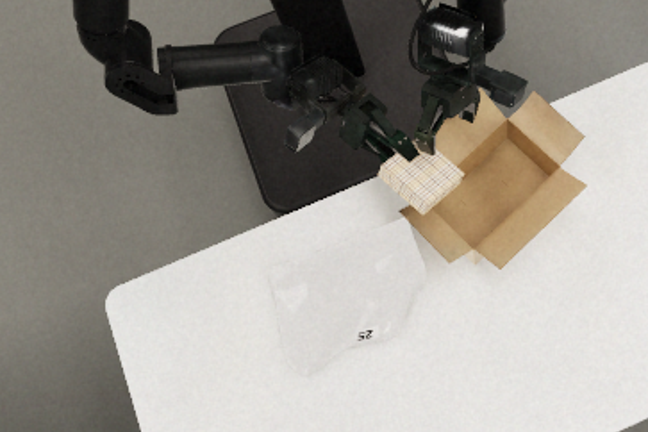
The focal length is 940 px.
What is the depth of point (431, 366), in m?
1.65
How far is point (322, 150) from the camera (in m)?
2.40
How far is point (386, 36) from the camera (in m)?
2.51
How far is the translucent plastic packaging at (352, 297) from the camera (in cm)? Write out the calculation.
True size ≈ 28.1 cm
Endpoints: (278, 324), (426, 271)
Apparent size = √((426 − 278)² + (324 − 271)²) = 157 px
Distance = focal length × true size ÷ apparent size = 940 × 28.1 ÷ 157 = 168.2 cm
